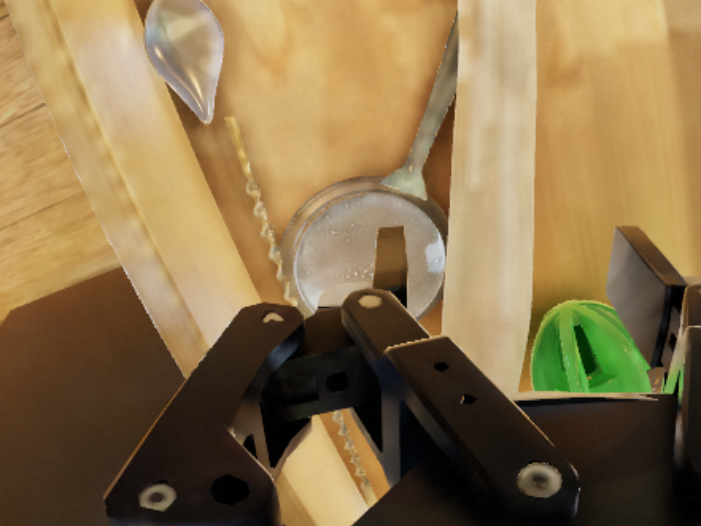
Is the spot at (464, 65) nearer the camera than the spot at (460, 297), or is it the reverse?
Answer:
The spot at (464, 65)
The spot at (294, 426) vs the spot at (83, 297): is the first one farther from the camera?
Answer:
No
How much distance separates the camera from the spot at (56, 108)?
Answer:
14.3 centimeters
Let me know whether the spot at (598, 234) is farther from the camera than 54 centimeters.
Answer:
No
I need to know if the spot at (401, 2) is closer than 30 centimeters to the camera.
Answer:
Yes
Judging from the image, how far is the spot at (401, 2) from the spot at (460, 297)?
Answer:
11.9 centimeters
